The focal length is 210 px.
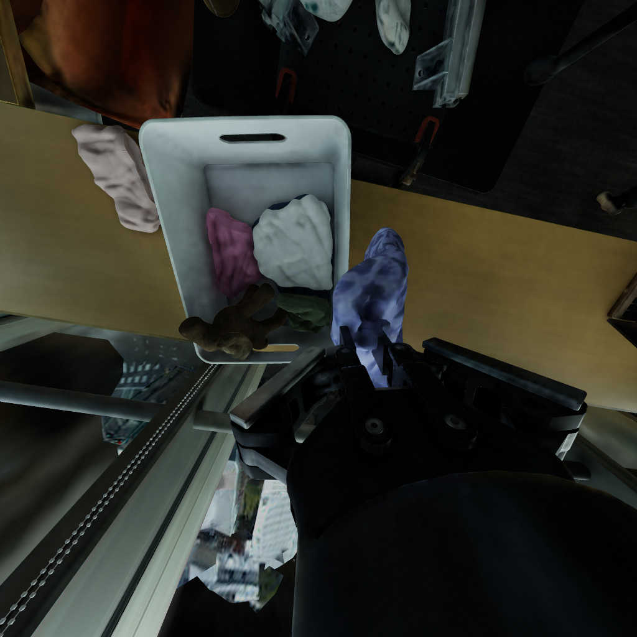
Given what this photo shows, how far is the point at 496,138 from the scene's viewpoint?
0.40 m

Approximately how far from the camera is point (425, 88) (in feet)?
1.18

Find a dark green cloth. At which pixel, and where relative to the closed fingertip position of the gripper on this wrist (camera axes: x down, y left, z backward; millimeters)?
(295, 308), offset (-35, 78, -253)

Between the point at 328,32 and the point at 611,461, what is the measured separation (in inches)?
42.45

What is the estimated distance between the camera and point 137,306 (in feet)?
1.77

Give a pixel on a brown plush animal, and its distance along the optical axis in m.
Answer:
(232,323), 0.394 m

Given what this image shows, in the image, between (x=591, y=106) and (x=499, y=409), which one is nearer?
(x=499, y=409)

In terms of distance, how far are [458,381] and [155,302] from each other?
0.65 metres

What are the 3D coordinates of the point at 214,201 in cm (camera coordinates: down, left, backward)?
(-25.0, 22.3, -44.7)

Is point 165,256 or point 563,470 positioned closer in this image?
point 563,470

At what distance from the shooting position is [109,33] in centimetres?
38.9

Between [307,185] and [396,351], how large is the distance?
0.44 m

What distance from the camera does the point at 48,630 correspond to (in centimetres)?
20.5

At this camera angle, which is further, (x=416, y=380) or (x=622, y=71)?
(x=622, y=71)

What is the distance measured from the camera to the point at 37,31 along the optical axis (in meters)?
0.33

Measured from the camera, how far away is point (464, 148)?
405 millimetres

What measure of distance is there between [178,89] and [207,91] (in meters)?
0.45

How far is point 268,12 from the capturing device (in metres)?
0.31

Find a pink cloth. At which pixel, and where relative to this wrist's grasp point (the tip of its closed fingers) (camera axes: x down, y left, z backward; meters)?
(236, 239), offset (-0.173, 0.197, -0.249)

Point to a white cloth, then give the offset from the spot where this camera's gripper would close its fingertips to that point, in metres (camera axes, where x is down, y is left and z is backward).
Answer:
(290, 240), offset (-0.170, 0.088, -0.249)

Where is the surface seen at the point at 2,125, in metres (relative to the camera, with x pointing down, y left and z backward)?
(-0.373, 0.611, -0.404)
